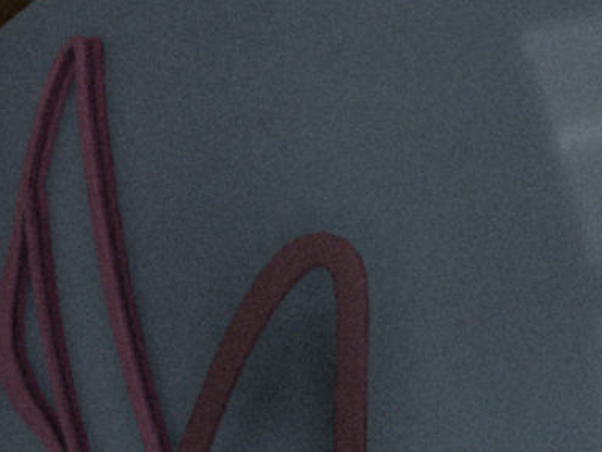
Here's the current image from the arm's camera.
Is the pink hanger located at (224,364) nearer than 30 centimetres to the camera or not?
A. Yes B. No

A

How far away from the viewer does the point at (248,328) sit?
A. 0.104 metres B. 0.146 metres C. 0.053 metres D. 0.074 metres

B

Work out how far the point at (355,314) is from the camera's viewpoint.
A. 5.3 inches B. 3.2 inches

A

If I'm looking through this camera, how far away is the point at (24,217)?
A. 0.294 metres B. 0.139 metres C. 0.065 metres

A

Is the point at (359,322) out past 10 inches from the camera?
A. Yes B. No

B

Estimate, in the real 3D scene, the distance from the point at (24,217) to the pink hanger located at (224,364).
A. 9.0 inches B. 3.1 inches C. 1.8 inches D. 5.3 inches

A

